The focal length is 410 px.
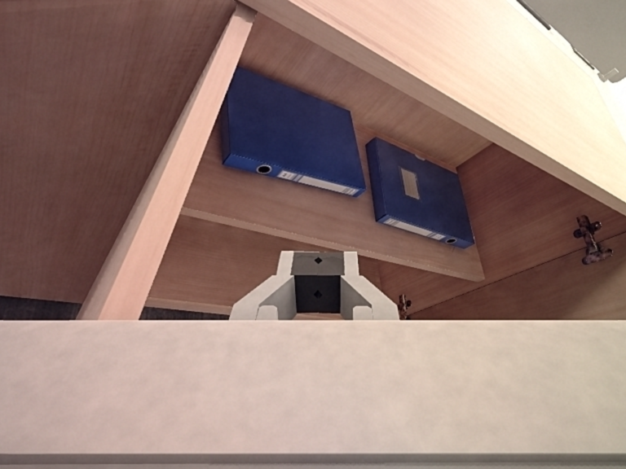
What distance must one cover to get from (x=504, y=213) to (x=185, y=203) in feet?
2.697

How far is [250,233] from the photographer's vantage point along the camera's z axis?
1217mm

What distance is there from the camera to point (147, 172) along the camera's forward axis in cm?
52.5

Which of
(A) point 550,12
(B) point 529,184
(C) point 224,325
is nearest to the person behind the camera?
(C) point 224,325

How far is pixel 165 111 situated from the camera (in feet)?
1.426

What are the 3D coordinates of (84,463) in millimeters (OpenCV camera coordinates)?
(-45, 45, 83)

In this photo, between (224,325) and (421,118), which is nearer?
(224,325)

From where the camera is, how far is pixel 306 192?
2.752 ft

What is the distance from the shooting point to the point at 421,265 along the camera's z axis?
962mm

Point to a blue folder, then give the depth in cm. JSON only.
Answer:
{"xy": [397, 202], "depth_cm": 93.4}

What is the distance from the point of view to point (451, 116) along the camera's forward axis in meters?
0.458

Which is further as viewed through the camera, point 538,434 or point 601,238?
point 601,238

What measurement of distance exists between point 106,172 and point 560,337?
53.7 cm

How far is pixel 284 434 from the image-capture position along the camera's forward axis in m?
0.083

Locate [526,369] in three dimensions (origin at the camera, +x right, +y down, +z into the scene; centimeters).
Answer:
(5.0, 3.2, 9.3)

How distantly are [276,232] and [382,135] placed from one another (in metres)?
0.488

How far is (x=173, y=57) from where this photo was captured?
37.6 centimetres

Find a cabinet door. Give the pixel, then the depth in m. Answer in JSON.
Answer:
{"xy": [155, 220], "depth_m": 0.216}

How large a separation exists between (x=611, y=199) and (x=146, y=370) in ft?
2.539
